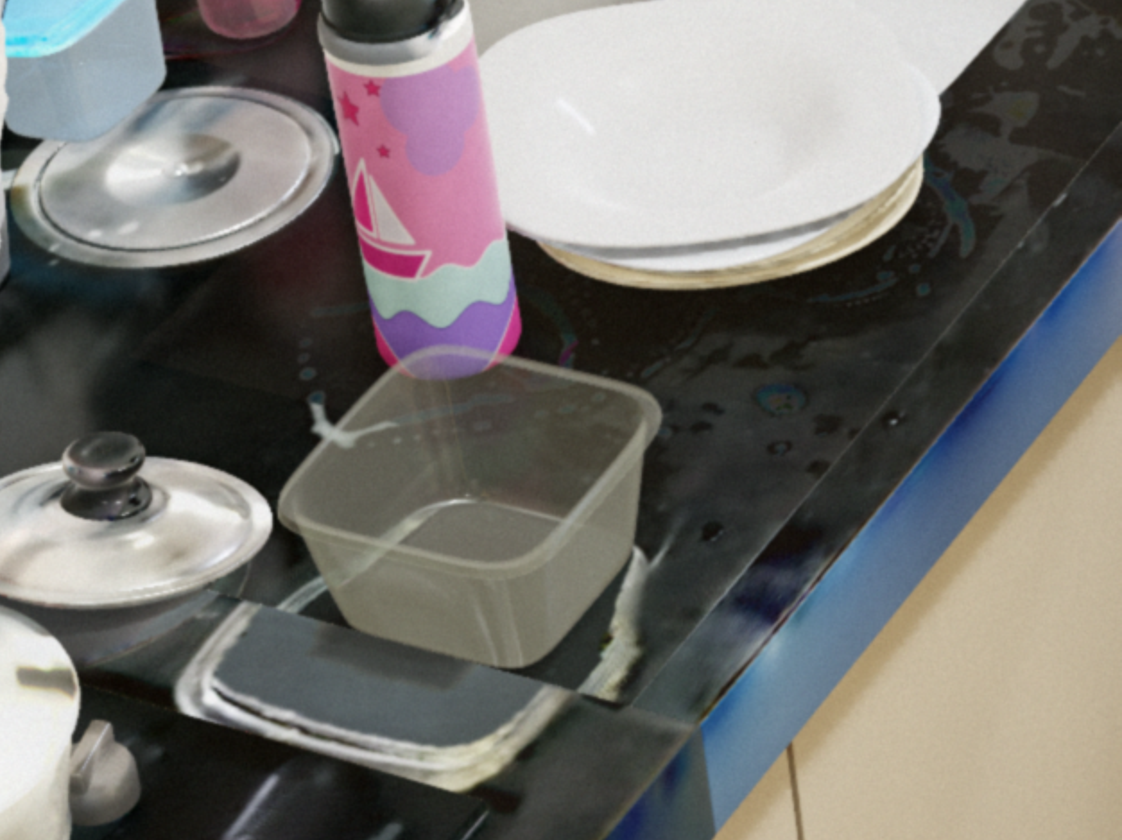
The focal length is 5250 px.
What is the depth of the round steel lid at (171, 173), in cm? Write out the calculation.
Actual span ≈ 14.3 cm
Edges: (41, 199), (308, 146)
Span in pixels = √((308 − 41)² + (199 − 146)²) = 272 px
Distance from the camera = focal length × actual span ÷ span in pixels = 5250 × 14.3 ÷ 272 = 276.0 cm
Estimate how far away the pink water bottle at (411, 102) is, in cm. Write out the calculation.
Actual span ≈ 7.1 cm
Edges: (335, 113), (483, 92)
Span in pixels = √((483 − 335)² + (113 − 92)²) = 149 px
Distance from the camera = focal length × actual span ÷ span in pixels = 5250 × 7.1 ÷ 149 = 250.2 cm
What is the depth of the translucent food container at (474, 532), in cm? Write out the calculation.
Actual span ≈ 15.7 cm
Edges: (302, 460), (634, 543)
Span in pixels = √((634 − 302)² + (543 − 460)²) = 342 px
Distance from the camera = focal length × actual span ÷ span in pixels = 5250 × 15.7 ÷ 342 = 241.0 cm
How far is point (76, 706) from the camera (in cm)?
204.6
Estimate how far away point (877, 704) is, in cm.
250.6
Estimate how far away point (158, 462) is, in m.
2.534
